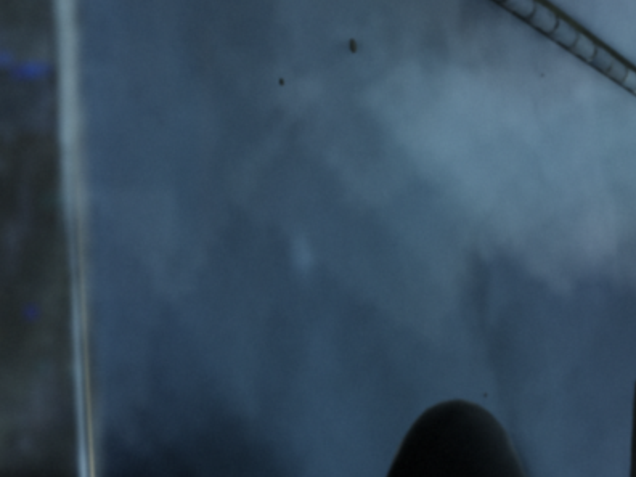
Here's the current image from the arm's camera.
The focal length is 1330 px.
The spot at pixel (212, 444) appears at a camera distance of 111mm.
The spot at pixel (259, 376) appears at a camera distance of 120mm.
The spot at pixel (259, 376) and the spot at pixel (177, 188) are 20mm apart.
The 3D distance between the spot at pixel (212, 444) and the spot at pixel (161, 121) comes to 27mm.
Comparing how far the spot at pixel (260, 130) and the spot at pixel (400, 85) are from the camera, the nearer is the spot at pixel (260, 130).
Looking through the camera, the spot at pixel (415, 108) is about 162mm away.
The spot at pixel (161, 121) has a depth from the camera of 109mm.
